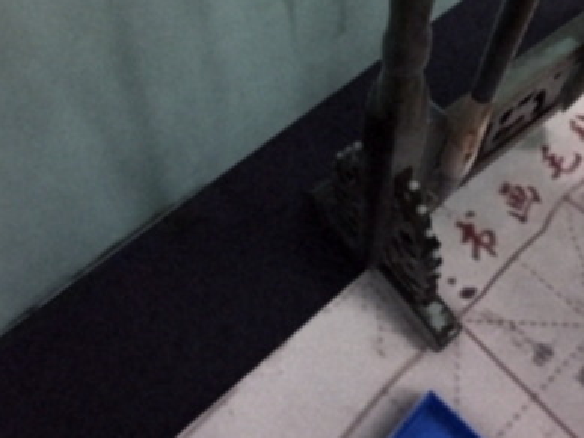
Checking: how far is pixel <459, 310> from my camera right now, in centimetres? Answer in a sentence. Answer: It's 22.7 cm away.
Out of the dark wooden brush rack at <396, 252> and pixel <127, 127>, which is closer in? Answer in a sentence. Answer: The dark wooden brush rack at <396, 252> sits closer.
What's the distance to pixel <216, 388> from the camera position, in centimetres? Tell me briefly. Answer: Estimated at 23.2 cm.
